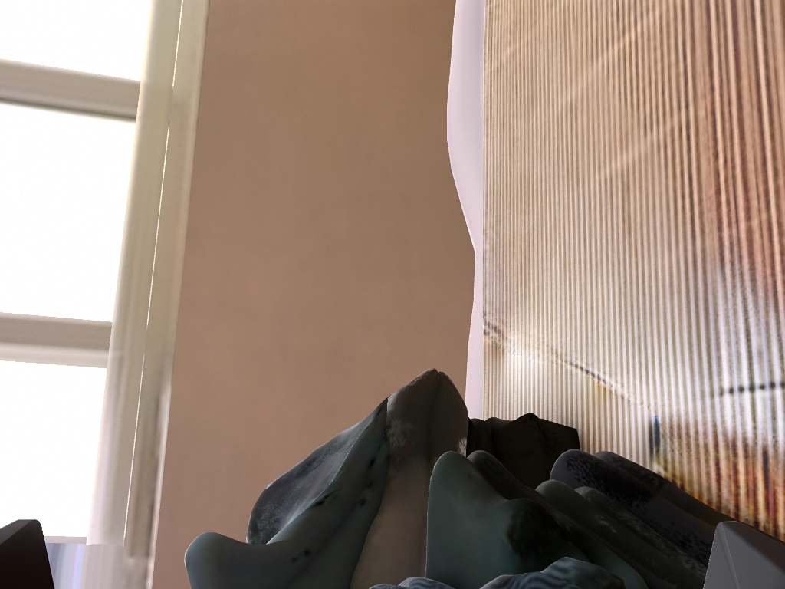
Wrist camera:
To line the gripper up with the dark folded clothing @ (330, 489), it needs to move 0.04 meters left.
To line the gripper up with the surface at (648, 435), it needs to move 0.16 meters right.
To line the gripper up with the surface at (783, 37), it needs to move 0.20 meters right.
To line the gripper up with the surface at (757, 187), it needs to move 0.19 meters right.
